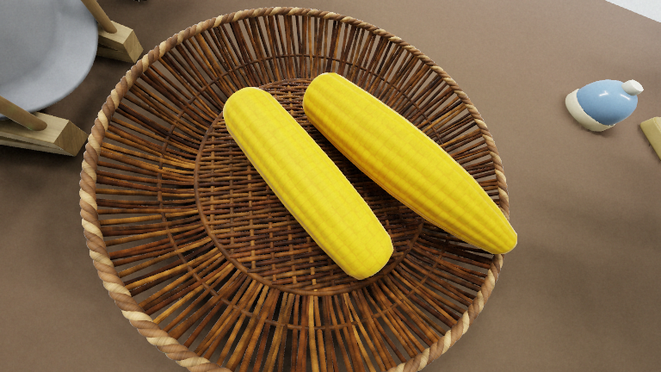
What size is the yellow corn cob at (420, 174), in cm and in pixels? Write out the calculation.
Physical size ≈ 17.2 cm
Endpoints: (309, 85), (513, 248)
Size in the image = √((513 - 309)² + (248 - 85)²) = 261 px
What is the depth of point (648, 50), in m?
0.413
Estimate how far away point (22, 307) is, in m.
0.123
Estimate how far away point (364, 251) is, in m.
0.121
